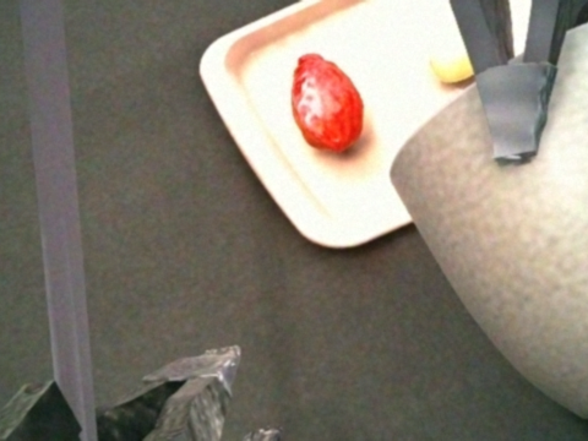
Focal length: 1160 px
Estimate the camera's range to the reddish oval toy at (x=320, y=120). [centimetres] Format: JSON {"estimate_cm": 53.9}
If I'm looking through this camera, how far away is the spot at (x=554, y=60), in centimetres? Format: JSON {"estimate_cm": 36.1}
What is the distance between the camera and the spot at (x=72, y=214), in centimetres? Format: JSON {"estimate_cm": 36.2}
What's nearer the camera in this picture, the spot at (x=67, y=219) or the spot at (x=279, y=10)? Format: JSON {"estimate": "spot at (x=67, y=219)"}
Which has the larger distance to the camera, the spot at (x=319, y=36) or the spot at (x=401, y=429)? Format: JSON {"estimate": "spot at (x=319, y=36)"}
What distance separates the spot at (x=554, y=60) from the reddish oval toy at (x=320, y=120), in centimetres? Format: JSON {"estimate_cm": 19.1}
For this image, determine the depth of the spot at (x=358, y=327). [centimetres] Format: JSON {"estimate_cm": 50.7}
